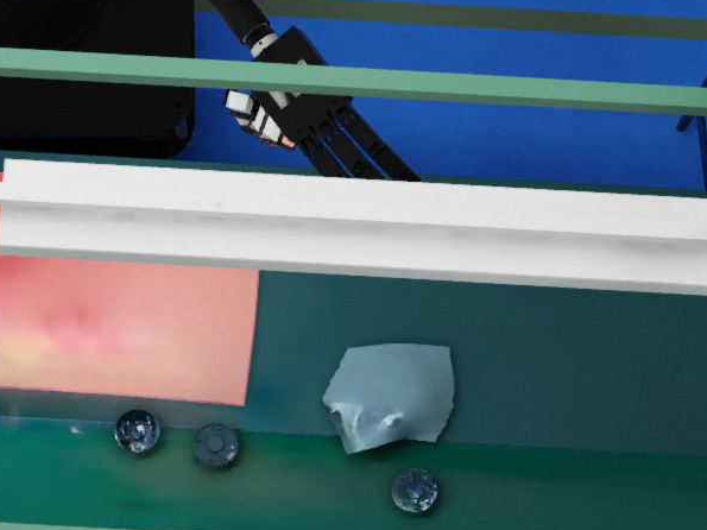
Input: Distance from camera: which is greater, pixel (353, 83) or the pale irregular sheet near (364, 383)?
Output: The pale irregular sheet near (364, 383)
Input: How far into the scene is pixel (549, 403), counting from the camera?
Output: Around 15.9 feet
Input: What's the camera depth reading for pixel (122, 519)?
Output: Around 15.6 feet
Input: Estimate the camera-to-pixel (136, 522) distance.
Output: Around 15.6 feet
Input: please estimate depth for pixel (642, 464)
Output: Around 15.8 feet
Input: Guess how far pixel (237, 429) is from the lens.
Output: Around 15.8 feet
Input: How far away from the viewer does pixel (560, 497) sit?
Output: Around 15.7 feet
